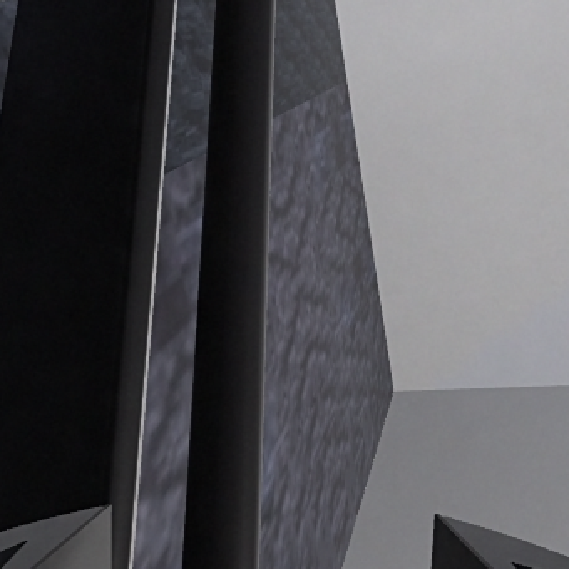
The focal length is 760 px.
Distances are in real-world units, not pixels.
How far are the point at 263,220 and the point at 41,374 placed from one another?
104 mm

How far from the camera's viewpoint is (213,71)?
19.8 cm

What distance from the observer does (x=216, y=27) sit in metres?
0.201

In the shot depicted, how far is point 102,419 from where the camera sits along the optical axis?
0.685 feet

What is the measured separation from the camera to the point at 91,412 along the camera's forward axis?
0.704ft

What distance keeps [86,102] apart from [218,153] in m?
0.099

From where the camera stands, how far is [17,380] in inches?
10.20

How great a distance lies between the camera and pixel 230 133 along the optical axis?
0.618 feet

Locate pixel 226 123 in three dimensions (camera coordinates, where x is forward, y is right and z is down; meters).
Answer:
(0.190, -0.014, -0.041)

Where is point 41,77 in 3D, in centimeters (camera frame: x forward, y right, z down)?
(30.7, -9.9, -8.5)

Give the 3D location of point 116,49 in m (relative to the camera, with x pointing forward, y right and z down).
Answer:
(0.255, -0.057, -0.080)

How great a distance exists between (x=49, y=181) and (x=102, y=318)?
79mm

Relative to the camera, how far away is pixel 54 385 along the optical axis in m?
0.237

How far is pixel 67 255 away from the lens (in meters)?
0.250

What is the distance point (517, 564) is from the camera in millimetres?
94
